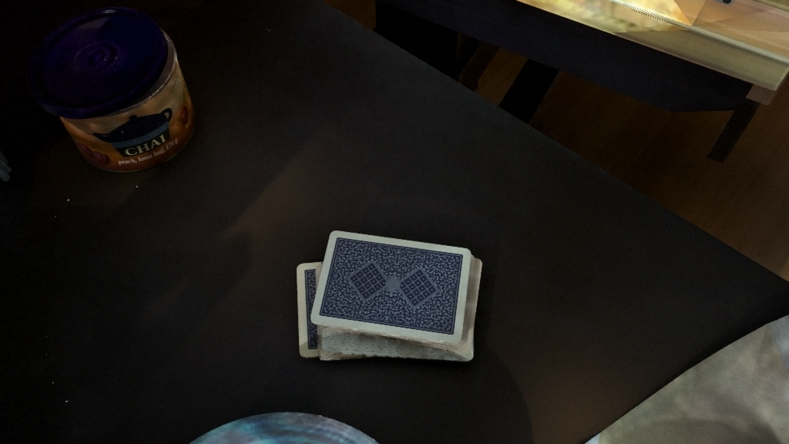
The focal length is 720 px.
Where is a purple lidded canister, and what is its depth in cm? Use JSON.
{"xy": [80, 63], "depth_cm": 46.0}
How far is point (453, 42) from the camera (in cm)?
66.6
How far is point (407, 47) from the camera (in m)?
0.702
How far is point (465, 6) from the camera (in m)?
0.608
